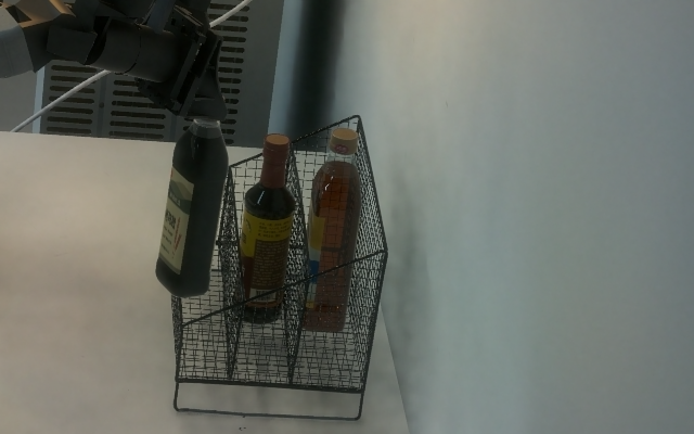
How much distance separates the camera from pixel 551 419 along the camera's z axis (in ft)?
8.097

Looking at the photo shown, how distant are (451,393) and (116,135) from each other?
117.9cm

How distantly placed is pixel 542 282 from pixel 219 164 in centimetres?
56.2

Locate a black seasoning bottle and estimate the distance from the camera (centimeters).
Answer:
(192, 169), 297.3 centimeters

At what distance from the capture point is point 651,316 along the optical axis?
2149 millimetres

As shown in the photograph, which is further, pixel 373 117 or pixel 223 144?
pixel 373 117

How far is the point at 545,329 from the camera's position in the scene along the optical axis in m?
2.515

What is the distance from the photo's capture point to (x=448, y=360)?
117.25 inches

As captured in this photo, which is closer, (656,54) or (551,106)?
(656,54)

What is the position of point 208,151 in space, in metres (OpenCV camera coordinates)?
(-0.155, -0.074, 2.969)

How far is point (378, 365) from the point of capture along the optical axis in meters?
3.318

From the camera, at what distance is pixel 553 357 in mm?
2476

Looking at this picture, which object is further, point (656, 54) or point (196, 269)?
point (196, 269)

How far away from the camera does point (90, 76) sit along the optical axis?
3.917 m

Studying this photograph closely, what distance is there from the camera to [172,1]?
2.862 meters

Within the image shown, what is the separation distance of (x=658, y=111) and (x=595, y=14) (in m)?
0.256

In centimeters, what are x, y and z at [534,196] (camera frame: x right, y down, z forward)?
(18.4, -2.0, 260.4)

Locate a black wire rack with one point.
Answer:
[177, 333]

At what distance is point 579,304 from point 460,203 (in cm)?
59.5
